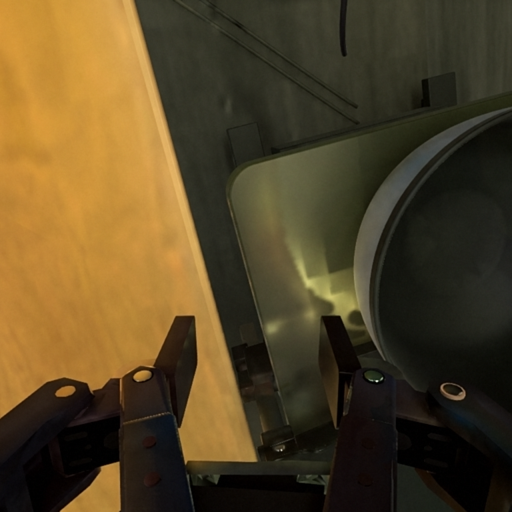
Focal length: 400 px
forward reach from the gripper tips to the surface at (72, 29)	11.3 cm
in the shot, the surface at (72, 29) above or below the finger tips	above
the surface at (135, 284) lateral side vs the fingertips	left
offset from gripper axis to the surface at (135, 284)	left by 8.3 cm, then down by 2.6 cm
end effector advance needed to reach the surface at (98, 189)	11.5 cm
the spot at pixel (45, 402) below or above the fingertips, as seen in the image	below
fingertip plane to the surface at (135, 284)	11.8 cm
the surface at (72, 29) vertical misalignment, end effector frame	up by 13.0 cm
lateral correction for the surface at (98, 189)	left
